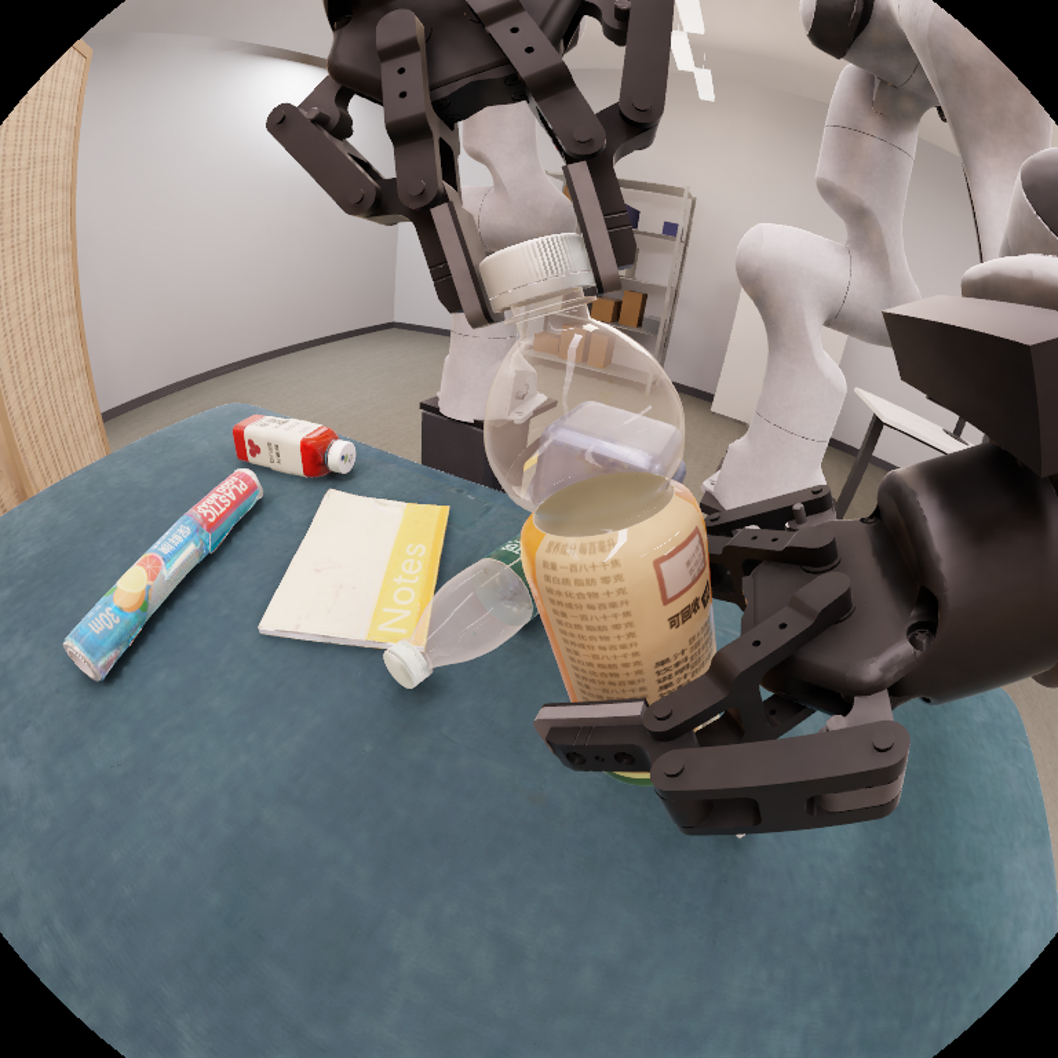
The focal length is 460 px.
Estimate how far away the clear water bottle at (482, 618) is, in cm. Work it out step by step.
Physical size ≈ 6.1 cm
Opposite edges: (454, 576), (499, 644)
Size in pixels = √((499 − 454)² + (644 − 576)²) = 82 px
Distance = focal length × physical size ÷ size in pixels = 460 × 6.1 ÷ 82 = 34.2 cm
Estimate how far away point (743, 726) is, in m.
0.108
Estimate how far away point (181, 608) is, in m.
0.336
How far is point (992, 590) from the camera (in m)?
0.068
